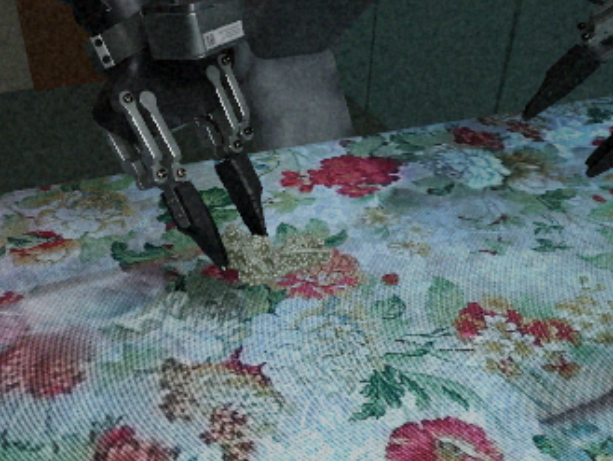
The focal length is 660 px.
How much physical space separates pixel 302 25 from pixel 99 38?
67.6 cm

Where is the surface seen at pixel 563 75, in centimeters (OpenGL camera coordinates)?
(17.7, 11.1, -48.6)

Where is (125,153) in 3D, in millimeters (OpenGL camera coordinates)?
(-110, 48, -390)

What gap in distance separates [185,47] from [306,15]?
672 mm

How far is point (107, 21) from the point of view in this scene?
14.56 inches

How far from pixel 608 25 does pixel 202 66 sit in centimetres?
27.6

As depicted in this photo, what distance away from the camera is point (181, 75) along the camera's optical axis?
0.397m

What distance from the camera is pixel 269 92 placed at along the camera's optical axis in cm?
113.0

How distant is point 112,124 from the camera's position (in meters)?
0.374

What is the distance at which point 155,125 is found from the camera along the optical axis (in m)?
0.373

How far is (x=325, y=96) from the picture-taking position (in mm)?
1155

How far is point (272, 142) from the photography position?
1127 millimetres

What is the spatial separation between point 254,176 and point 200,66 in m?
0.076

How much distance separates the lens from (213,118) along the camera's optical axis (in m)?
0.438

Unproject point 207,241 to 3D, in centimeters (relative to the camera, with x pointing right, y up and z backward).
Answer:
(-6.2, -0.5, -39.9)

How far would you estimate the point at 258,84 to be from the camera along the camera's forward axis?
113.7 centimetres
